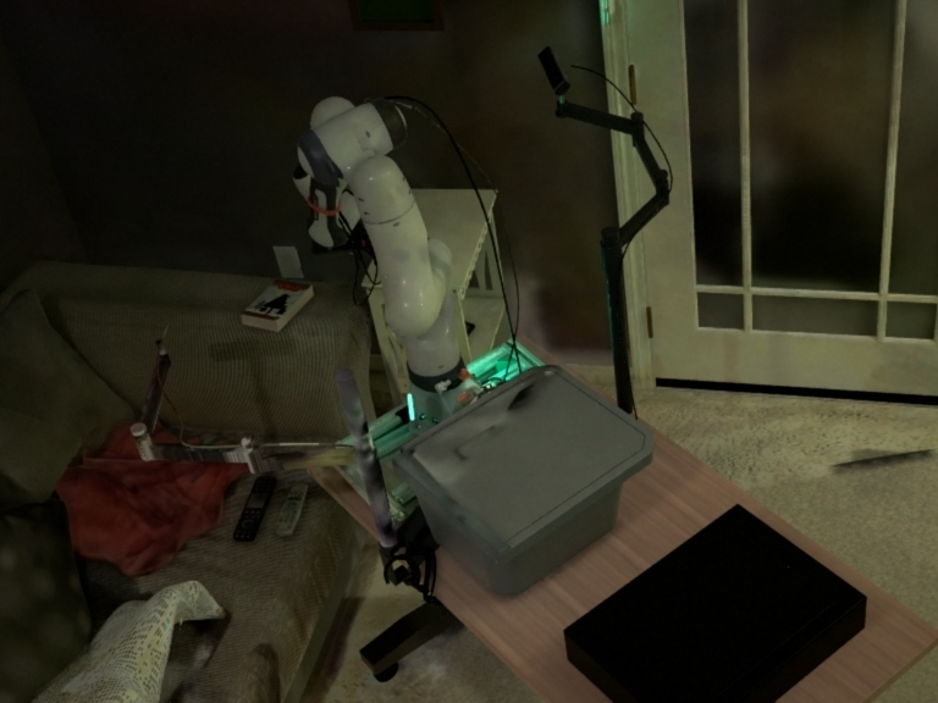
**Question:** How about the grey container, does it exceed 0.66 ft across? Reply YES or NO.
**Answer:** YES.

